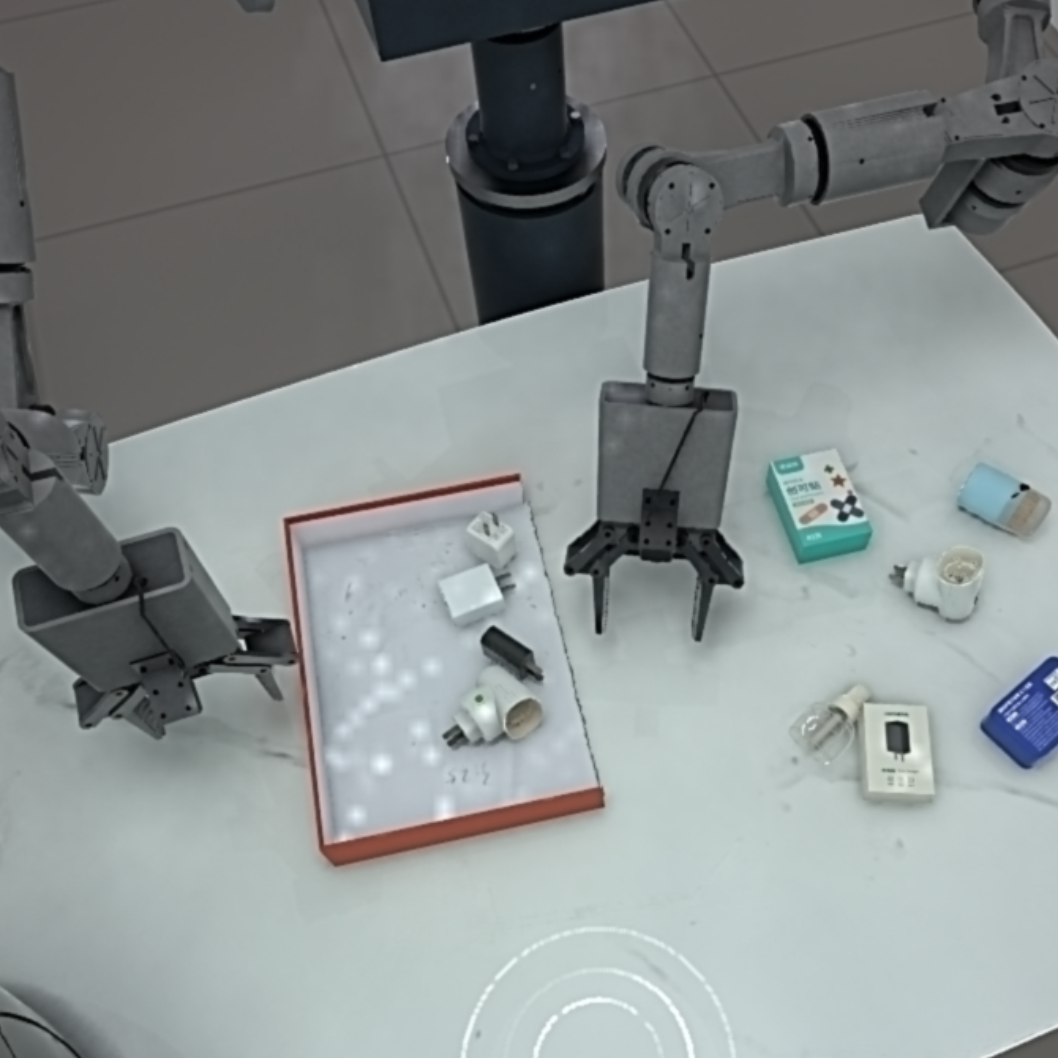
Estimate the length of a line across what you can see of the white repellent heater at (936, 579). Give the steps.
Physical size ≈ 5.6 cm
Opposite edges: (924, 603), (956, 546)
Size in the image = √((956 − 924)² + (603 − 546)²) = 65 px
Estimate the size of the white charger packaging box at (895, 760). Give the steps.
Physical size ≈ 8.1 cm
Opposite edges: (893, 704), (898, 801)
Size in the image = √((898 − 893)² + (801 − 704)²) = 97 px
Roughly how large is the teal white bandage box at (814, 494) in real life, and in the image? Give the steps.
Physical size ≈ 10.2 cm
Opposite edges: (799, 456), (839, 555)
Size in the image = √((839 − 799)² + (555 − 456)²) = 107 px
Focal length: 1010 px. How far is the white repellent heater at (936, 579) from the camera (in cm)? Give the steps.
Depth = focal length × physical size / size in the image = 1010 × 5.6 / 65 = 87.0 cm
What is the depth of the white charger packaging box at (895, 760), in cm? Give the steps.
Depth = focal length × physical size / size in the image = 1010 × 8.1 / 97 = 84.3 cm
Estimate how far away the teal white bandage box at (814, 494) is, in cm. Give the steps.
Depth = focal length × physical size / size in the image = 1010 × 10.2 / 107 = 96.3 cm
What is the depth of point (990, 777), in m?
0.845
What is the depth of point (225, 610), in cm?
66.5
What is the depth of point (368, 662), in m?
0.886
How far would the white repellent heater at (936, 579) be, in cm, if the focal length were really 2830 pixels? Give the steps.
Depth = focal length × physical size / size in the image = 2830 × 5.6 / 65 = 243.8 cm
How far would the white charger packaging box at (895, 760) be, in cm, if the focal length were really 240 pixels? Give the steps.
Depth = focal length × physical size / size in the image = 240 × 8.1 / 97 = 20.0 cm
